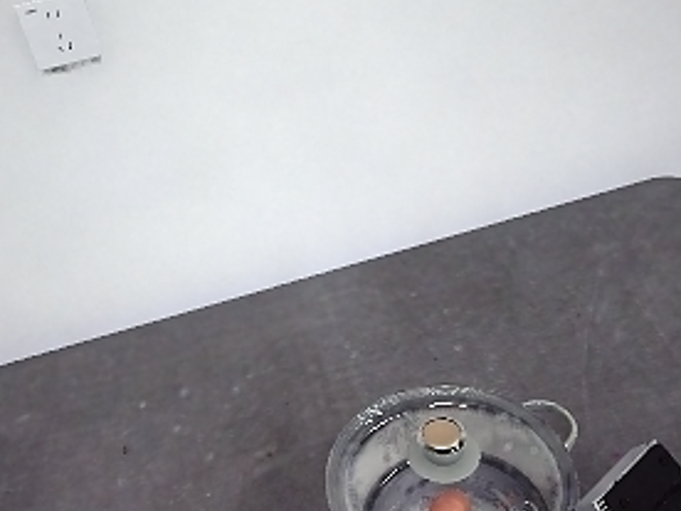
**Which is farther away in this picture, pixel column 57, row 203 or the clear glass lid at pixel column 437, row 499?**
Pixel column 57, row 203

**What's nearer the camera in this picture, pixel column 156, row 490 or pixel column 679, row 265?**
Pixel column 156, row 490

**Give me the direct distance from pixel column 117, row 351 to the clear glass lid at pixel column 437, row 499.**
Around 27 inches

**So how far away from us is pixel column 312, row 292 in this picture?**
Around 48 inches

